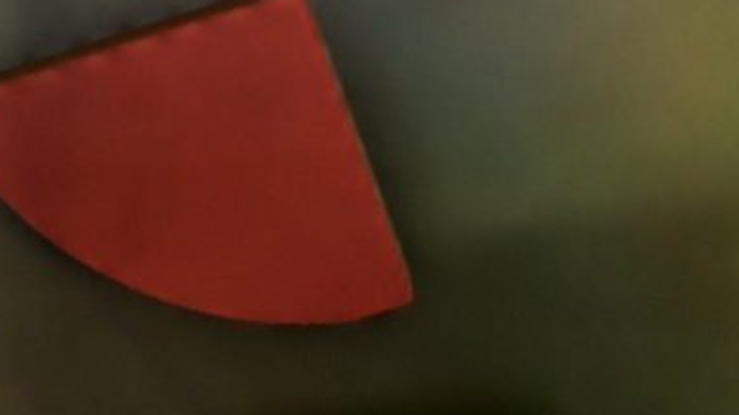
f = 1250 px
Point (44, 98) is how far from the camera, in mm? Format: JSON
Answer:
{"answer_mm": 82}
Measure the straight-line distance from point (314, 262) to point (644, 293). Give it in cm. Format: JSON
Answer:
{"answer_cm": 2.6}
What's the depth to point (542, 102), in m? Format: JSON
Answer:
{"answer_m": 0.087}
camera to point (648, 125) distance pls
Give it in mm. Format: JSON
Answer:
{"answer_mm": 88}
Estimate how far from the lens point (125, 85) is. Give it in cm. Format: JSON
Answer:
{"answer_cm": 8.2}
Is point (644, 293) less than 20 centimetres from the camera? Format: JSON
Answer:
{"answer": true}
